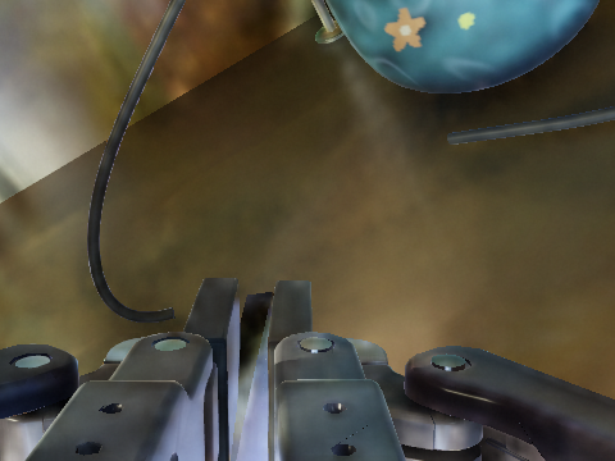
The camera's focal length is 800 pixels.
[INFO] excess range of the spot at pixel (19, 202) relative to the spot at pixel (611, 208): 19 cm
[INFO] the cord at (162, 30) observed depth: 23 cm
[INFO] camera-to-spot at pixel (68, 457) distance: 7 cm
